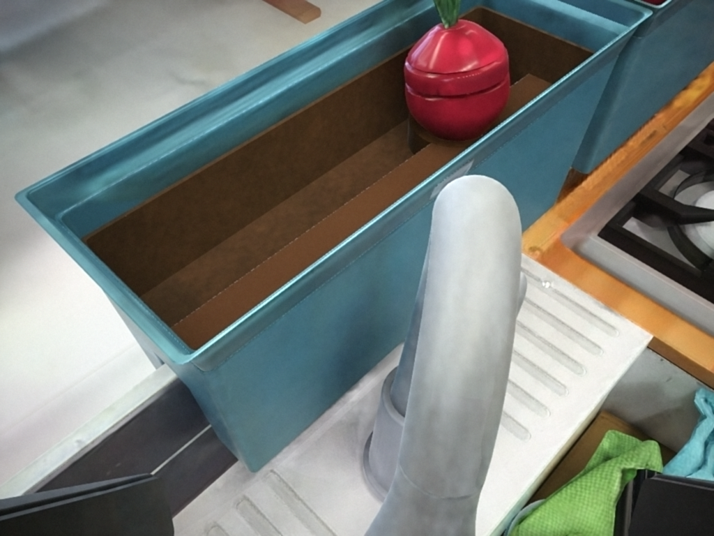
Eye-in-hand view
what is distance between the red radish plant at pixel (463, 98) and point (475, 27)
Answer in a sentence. The estimated distance from point (475, 27) to the red radish plant at pixel (463, 98) is 33 mm.
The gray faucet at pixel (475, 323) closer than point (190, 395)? Yes
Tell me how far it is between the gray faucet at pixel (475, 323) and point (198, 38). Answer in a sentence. Between the gray faucet at pixel (475, 323) and point (198, 38), the distance is 1703 mm.
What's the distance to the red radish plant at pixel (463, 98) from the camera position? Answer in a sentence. Measured from the camera, the red radish plant at pixel (463, 98) is 284 mm away.
